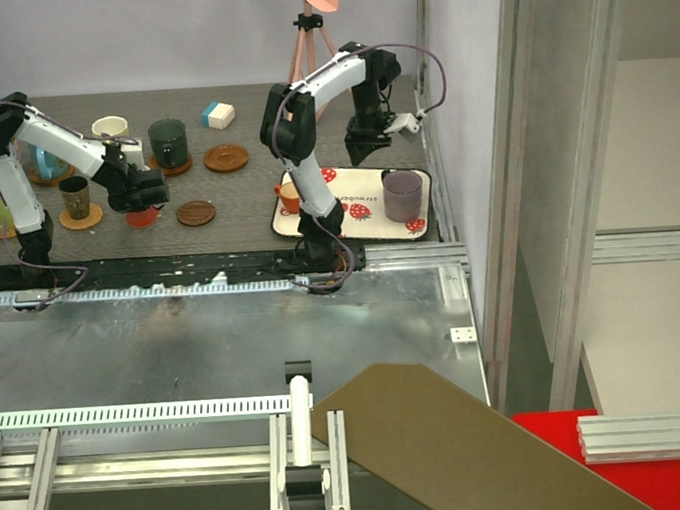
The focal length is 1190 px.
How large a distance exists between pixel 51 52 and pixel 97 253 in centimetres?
73.9

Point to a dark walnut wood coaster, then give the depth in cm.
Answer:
[186, 213], 270.3 cm

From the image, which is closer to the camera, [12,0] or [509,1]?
[509,1]

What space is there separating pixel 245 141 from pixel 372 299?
67.5 centimetres

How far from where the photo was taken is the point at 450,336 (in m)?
2.363

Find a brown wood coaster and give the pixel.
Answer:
(219, 155)

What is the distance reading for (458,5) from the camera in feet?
8.029

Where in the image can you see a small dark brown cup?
(68, 190)

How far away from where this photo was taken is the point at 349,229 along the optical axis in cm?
263.8

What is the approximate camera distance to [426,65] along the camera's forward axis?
312.8 cm

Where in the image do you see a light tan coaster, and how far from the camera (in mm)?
(98, 211), 2720 mm

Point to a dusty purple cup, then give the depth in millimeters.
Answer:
[400,182], 2674 millimeters

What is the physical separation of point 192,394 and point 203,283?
0.322 meters

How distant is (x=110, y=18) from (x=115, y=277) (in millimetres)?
828

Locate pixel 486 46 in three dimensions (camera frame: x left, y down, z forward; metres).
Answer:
(-0.260, -0.369, 2.106)

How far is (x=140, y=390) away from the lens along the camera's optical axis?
2280mm

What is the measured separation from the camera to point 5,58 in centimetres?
309.1

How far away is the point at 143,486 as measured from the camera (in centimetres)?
213.2

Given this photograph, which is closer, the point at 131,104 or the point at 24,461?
the point at 24,461

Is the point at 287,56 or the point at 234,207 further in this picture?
the point at 287,56

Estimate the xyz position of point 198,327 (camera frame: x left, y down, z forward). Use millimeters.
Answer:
(288, 147, 2412)

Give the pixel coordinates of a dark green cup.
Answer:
[162,138]

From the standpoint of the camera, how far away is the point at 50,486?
82.24 inches
